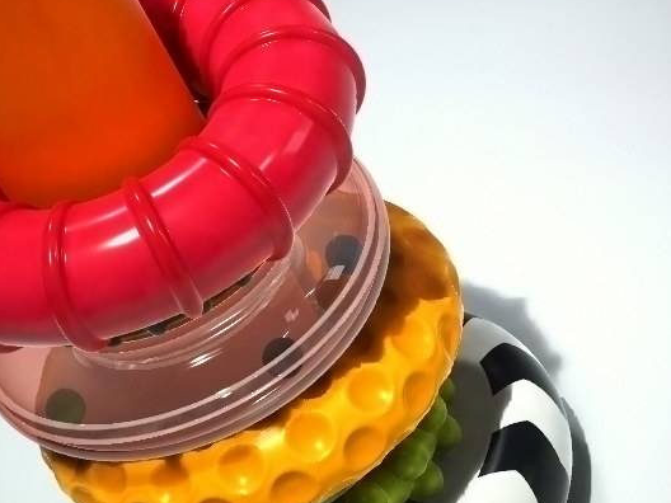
the spot at (558, 88) distance from lens (centimeters): 75.0
the spot at (558, 88) to the pink ring at (212, 215) dist (centimeters): 20.4
distance from the spot at (540, 442) to the spot at (376, 396) (centimeters): 4.6
depth to the pink ring at (212, 215) (centimeters): 56.2
distance from the spot at (501, 484) to the spot at (460, 454) (centimeters): 1.4
the spot at (379, 123) z distance from camera (centimeters): 76.9
the spot at (460, 454) camera distance (centimeters): 63.3
